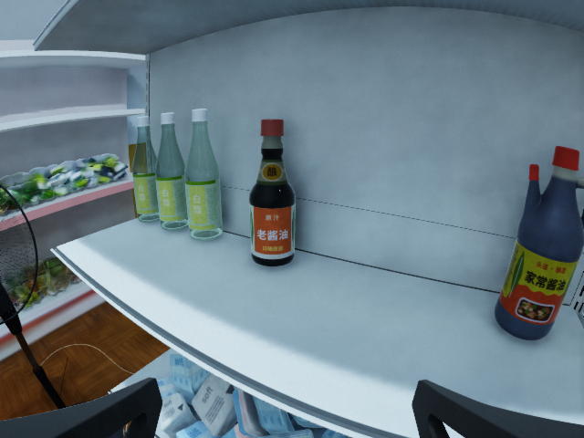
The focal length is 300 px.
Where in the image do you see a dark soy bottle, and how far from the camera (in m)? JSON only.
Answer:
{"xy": [265, 222], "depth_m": 0.422}

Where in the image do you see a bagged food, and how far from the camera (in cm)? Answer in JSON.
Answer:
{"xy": [25, 182], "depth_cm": 124.6}

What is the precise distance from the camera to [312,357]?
26.8 centimetres

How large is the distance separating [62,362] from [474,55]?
195.7 centimetres

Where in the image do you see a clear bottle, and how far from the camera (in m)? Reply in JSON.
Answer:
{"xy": [208, 172], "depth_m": 0.500}

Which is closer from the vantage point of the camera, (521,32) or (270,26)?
(521,32)

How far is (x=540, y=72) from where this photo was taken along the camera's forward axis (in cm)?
25.1

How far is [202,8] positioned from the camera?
34.6 cm

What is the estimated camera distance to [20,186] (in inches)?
47.89

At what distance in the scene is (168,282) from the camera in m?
0.39

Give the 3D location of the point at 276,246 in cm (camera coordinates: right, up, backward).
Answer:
(-2.3, -4.1, -43.4)

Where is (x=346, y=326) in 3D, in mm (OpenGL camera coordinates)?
(61, -120, -314)

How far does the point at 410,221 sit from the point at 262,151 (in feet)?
0.77

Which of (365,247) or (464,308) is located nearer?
(464,308)

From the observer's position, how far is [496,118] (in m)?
0.30

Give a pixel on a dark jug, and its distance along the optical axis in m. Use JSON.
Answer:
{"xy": [539, 285], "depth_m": 0.231}

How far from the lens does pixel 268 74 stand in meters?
0.45

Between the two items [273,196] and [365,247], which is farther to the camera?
[365,247]

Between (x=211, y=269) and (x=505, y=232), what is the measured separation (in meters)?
0.43

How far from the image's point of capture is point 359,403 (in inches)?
8.30

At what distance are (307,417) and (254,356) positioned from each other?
87 mm
